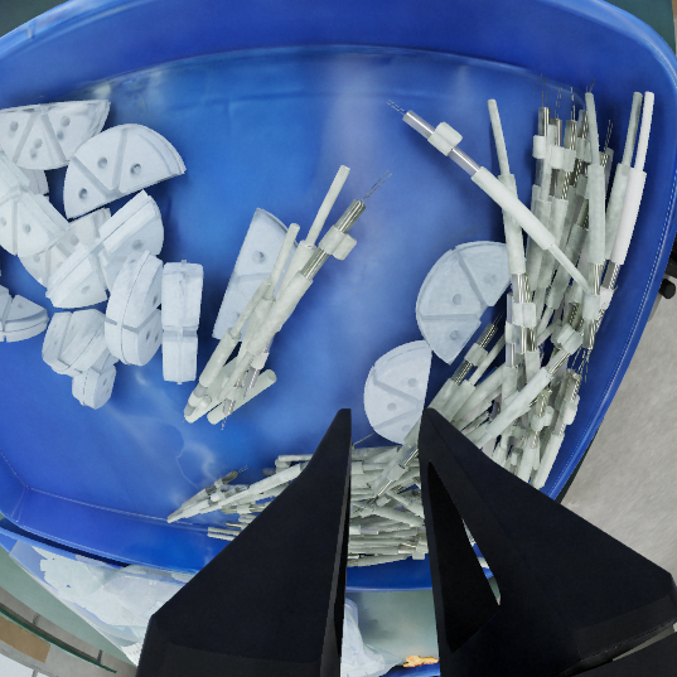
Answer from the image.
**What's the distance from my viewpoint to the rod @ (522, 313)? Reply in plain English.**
The camera sees the rod @ (522, 313) at a depth of 92 millimetres.

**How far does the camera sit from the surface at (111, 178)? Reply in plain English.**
The distance between the lens and the surface at (111, 178) is 84 millimetres.

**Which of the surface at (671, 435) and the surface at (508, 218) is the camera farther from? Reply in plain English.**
Of the surface at (671, 435) and the surface at (508, 218), the one farther from the camera is the surface at (671, 435).

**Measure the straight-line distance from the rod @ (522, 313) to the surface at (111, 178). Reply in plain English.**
A straight line from the rod @ (522, 313) to the surface at (111, 178) would be 117 millimetres long.

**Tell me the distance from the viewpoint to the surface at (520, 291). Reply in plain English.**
The camera is separated from the surface at (520, 291) by 91 millimetres.

